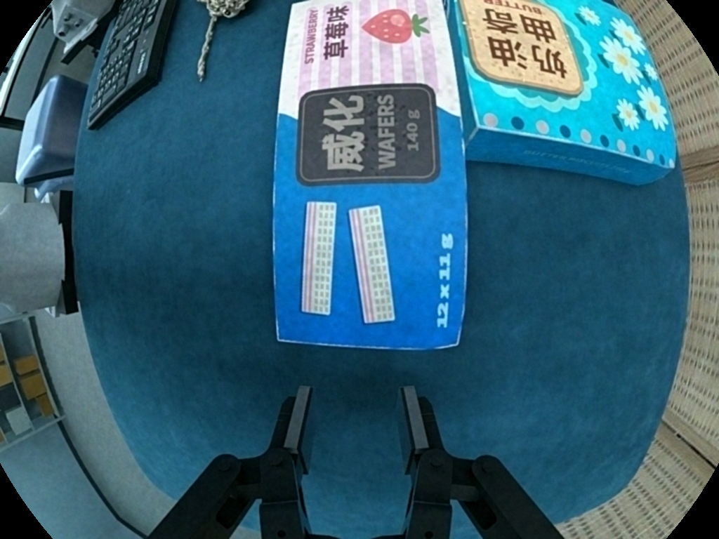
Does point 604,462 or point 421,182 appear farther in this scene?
point 604,462

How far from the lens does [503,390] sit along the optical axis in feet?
0.569

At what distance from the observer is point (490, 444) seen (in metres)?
0.179

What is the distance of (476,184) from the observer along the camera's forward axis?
0.164 m

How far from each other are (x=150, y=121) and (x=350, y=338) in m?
0.282

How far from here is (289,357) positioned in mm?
196

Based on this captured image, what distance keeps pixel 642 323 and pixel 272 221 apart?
31.2 cm

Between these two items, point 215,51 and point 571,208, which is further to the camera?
point 215,51

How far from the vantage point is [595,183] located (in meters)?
0.148

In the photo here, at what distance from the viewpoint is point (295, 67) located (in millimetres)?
125

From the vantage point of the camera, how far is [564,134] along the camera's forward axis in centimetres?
10.6

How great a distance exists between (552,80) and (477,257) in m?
0.120

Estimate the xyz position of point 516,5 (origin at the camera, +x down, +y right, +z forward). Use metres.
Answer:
(-0.162, 0.096, 0.098)

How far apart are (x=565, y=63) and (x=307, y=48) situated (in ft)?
0.491

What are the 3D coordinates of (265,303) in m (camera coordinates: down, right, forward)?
(0.025, -0.068, 0.194)

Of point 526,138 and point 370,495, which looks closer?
point 526,138

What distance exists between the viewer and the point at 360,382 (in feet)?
0.620

